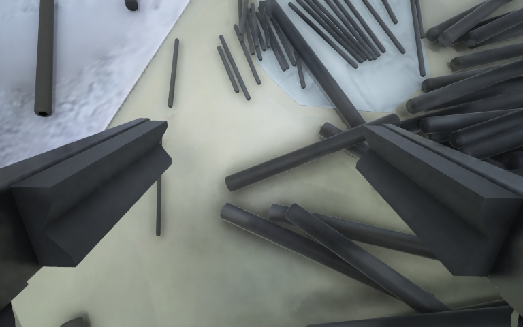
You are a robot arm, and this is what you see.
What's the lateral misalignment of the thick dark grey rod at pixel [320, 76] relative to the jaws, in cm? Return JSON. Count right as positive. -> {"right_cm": 4.4}
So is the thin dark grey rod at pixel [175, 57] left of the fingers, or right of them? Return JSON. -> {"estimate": "left"}
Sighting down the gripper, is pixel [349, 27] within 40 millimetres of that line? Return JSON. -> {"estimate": false}
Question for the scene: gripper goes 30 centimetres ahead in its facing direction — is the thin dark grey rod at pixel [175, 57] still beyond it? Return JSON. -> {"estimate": false}
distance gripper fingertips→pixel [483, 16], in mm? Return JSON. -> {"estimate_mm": 224}
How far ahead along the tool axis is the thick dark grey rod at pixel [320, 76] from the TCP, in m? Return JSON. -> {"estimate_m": 0.085}
